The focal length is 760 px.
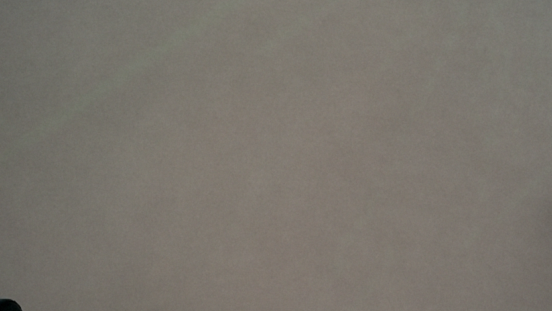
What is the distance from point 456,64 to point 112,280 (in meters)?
0.12

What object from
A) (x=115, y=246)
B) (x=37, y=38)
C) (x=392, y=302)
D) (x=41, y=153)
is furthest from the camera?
(x=37, y=38)

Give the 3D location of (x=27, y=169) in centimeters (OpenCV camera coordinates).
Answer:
(-7.7, 0.4, 24.2)

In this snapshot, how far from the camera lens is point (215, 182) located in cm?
22.5

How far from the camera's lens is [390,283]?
19.4 centimetres

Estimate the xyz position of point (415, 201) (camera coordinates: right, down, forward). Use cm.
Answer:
(3.9, 1.3, 20.9)

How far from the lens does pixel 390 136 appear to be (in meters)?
0.22

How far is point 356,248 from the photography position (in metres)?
0.20

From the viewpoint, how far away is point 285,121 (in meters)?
0.23

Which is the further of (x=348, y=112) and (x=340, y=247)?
(x=348, y=112)

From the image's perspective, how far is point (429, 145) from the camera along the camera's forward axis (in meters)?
0.22

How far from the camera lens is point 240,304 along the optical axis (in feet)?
0.65

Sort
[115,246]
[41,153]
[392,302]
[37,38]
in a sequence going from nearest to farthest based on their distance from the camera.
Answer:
[392,302]
[115,246]
[41,153]
[37,38]

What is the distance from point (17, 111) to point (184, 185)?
0.232 feet

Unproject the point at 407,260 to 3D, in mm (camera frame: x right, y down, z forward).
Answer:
(35, 28, 198)

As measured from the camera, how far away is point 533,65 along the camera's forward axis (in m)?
0.23

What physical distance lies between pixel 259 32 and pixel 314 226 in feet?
0.27

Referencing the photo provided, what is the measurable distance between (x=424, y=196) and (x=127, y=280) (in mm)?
85

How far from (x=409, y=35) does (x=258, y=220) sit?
84mm

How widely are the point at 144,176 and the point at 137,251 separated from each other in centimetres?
2.7

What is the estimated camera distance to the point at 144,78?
0.26 m

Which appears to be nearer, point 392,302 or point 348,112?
point 392,302

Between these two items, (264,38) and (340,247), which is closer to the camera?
(340,247)
